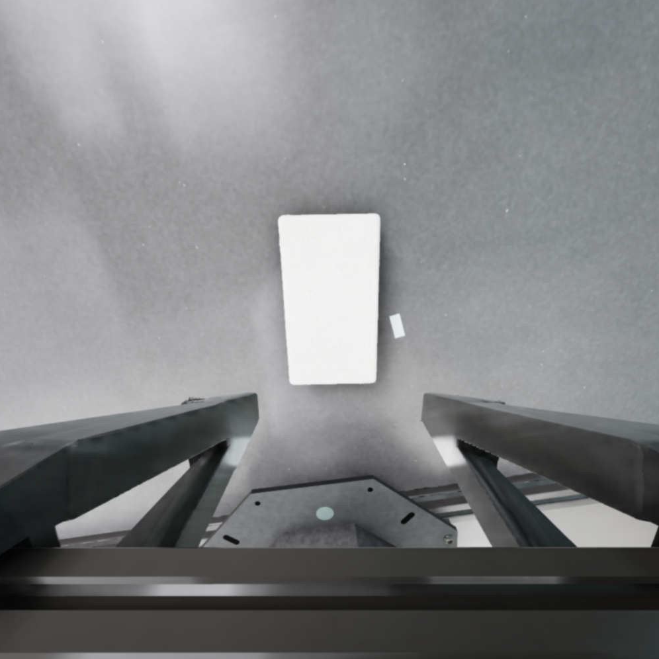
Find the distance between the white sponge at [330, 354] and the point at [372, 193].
Approx. 4.2 in.
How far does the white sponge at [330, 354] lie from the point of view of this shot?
Approx. 7.1 in.
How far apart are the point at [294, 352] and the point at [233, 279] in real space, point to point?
Approx. 2.7 in.
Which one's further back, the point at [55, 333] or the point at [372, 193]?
The point at [55, 333].
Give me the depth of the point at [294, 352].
Approx. 7.1 in.
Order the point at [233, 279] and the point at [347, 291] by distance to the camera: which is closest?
The point at [347, 291].
